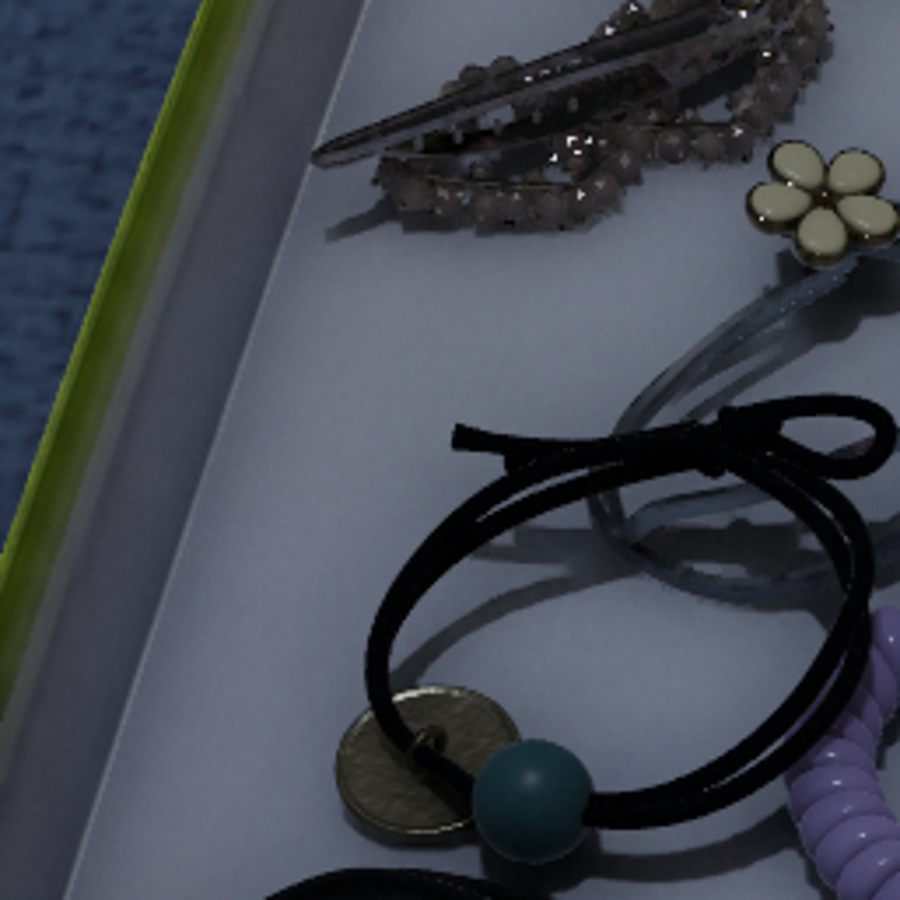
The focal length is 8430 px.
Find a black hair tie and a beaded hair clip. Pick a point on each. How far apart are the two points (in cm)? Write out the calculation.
Black hair tie: pixel (460, 747), depth ≈ 85.5 cm
Beaded hair clip: pixel (400, 141), depth ≈ 91.4 cm
Offset in the image plane ≈ 6.4 cm
Depth offset = 91.4 − 85.5 = 5.9 cm
Straight-line distance = √(offset in the image plane² + depth offset²) = √(6.4² + 5.9²) = 8.7 cm
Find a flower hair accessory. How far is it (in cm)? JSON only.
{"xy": [859, 222], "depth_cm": 89.8}
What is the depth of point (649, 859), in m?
0.847
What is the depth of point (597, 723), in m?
0.862
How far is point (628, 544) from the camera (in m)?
0.877
